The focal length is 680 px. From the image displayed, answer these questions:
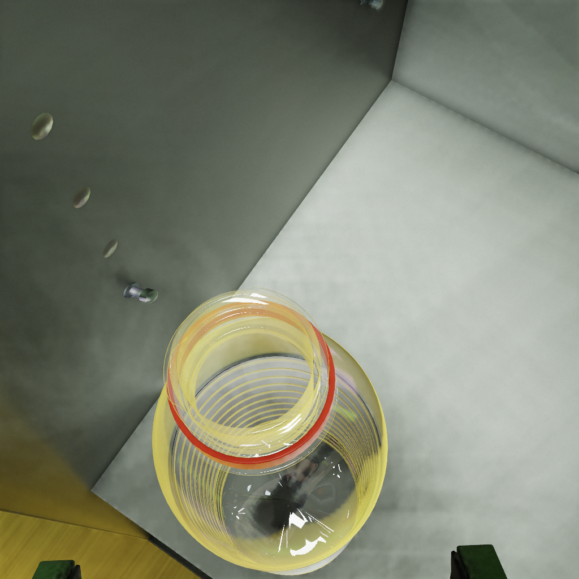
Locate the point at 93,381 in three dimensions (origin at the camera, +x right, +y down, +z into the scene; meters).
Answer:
(-0.073, 0.035, 0.255)

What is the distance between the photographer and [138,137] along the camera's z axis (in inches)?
7.56

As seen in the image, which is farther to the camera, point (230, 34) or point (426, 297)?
point (426, 297)

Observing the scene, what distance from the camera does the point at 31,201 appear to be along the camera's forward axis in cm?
16.4

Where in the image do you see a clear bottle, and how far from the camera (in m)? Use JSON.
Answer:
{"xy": [253, 375], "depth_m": 0.231}

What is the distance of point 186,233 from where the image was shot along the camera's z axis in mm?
259

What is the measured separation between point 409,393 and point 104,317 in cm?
16.7

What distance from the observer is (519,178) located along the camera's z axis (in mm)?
387

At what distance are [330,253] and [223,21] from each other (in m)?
0.184

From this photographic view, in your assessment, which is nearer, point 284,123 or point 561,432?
point 284,123

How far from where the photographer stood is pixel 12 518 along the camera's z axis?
63.2 centimetres

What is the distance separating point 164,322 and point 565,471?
7.93 inches

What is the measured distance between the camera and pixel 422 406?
1.106ft

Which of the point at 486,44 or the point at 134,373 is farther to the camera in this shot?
the point at 486,44

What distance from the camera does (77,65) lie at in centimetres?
15.3

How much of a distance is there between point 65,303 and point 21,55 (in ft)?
0.284

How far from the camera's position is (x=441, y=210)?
0.379 metres

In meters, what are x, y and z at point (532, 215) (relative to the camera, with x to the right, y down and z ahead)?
(0.134, -0.041, 0.378)
